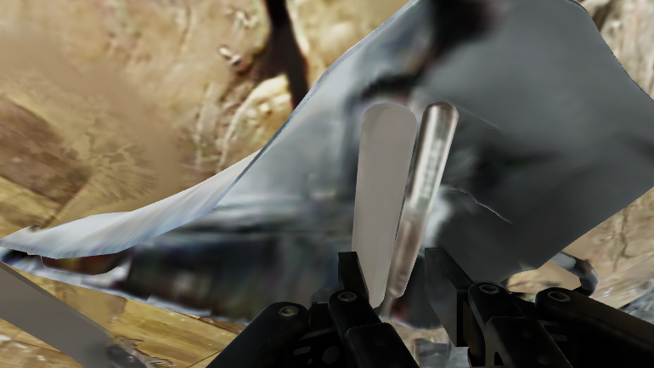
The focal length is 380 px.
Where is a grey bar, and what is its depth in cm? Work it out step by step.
Position in the image: (376, 201)
Edges: (355, 199), (400, 209)
Size in pixels = √((400 - 355)² + (209 - 199)²) = 46 px
True size ≈ 1.9 cm
Depth = focal length · true size / size in pixels = 380 · 1.9 / 46 = 15.7 cm
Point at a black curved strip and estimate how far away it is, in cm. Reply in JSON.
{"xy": [588, 271], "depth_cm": 24.0}
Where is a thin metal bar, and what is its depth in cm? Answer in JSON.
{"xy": [422, 178], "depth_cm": 14.8}
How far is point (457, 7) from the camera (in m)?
0.106
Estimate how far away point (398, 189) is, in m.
0.145
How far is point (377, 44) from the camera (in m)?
0.120
